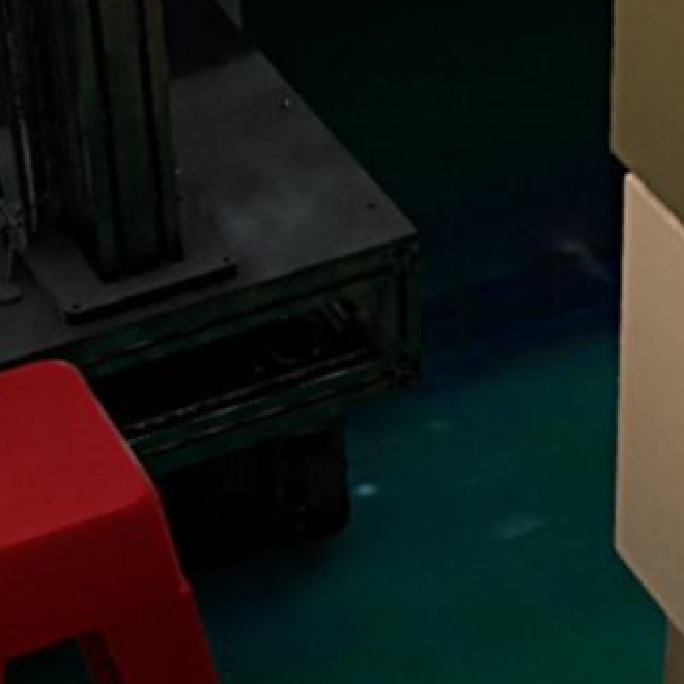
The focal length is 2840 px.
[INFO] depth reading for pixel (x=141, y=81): 2.48m.
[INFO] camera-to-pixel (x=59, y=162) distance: 2.57m.
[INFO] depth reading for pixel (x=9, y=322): 2.56m.
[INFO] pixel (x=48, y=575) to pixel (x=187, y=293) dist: 0.40m.
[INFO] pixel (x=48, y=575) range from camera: 2.26m.
